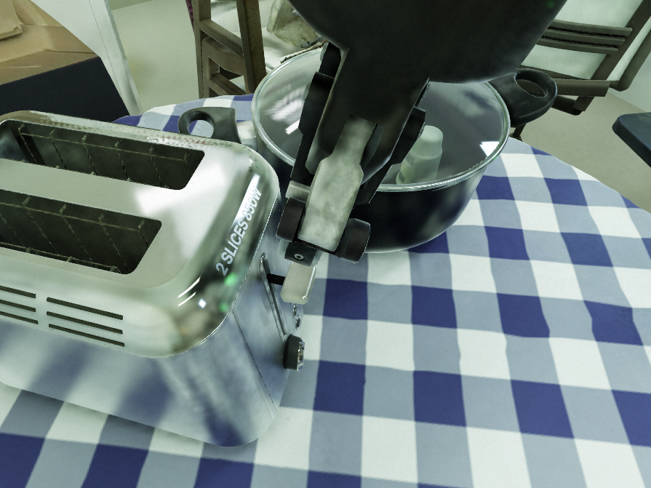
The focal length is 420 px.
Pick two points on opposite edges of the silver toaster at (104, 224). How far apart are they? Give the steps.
True size ≈ 19.8 cm
Opposite edges: (54, 398), (133, 125)
Apparent size = √((133 - 54)² + (398 - 125)²) = 284 px
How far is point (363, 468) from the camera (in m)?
0.31
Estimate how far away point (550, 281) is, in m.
0.41
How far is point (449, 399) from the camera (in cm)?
34.0
